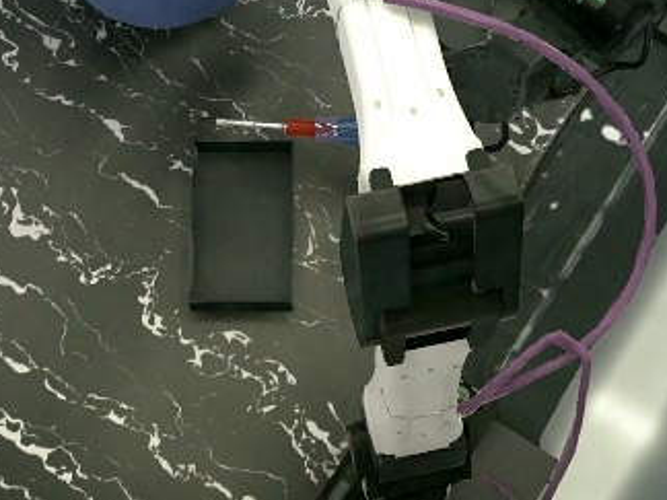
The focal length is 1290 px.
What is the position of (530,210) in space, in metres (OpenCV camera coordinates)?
(0.177, -0.035, 1.175)

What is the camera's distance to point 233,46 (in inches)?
48.14

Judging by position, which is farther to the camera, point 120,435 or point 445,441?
point 120,435

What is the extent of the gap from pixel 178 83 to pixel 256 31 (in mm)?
91

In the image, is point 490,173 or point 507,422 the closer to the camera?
point 490,173

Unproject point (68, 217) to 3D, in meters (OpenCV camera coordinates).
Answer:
(-0.240, -0.030, 1.162)

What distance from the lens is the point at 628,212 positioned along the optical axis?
1173mm

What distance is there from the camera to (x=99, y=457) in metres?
1.090

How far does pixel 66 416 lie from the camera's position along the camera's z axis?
1.101 meters

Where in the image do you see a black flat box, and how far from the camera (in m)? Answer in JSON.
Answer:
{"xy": [250, 202], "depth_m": 1.168}

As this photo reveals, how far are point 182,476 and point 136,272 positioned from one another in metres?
0.187

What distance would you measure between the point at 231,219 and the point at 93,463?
0.816 feet

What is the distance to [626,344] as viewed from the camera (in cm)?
113.3

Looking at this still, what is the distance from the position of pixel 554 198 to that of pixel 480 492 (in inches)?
11.05

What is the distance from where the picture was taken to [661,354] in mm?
1130

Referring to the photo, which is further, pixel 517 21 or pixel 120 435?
pixel 120 435

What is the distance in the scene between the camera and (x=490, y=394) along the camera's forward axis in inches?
33.10

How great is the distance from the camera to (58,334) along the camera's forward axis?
44.31 inches
